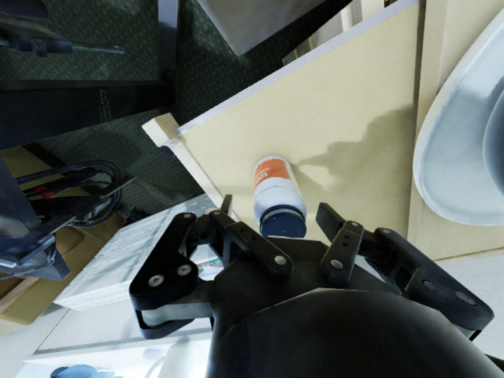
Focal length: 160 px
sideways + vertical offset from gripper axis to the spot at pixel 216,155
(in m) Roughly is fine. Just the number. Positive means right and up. -0.07, 0.04
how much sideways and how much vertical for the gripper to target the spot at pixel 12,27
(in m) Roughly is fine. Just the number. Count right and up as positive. -0.26, 0.17
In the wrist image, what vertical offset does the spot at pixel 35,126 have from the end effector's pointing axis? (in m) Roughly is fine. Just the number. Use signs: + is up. 0.08
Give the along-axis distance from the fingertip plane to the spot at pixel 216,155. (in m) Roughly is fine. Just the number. 0.05
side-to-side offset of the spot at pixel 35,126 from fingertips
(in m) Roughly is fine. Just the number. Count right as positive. -0.39
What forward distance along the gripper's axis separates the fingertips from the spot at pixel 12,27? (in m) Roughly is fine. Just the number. 0.04
